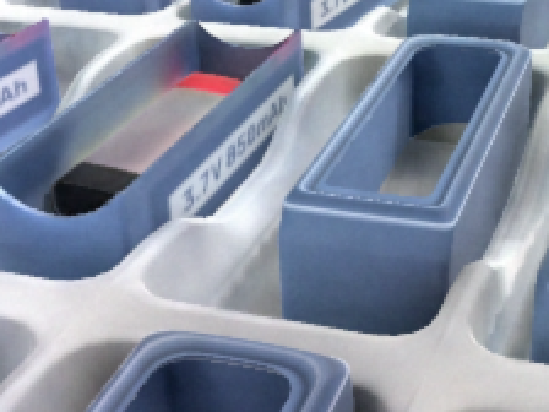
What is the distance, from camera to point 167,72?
0.769 ft

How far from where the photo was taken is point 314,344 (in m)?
0.15

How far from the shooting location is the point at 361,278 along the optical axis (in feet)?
0.55

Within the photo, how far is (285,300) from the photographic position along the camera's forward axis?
0.573 ft

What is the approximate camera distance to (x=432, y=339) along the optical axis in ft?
0.48

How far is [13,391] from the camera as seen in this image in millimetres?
142

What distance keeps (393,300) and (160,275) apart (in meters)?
0.04

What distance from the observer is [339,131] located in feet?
0.62

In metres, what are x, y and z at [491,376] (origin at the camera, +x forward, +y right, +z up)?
(0.138, 0.027, -0.021)

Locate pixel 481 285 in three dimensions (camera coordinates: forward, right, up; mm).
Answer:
(159, 29, -11)

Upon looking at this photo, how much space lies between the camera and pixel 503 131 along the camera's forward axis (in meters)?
0.20
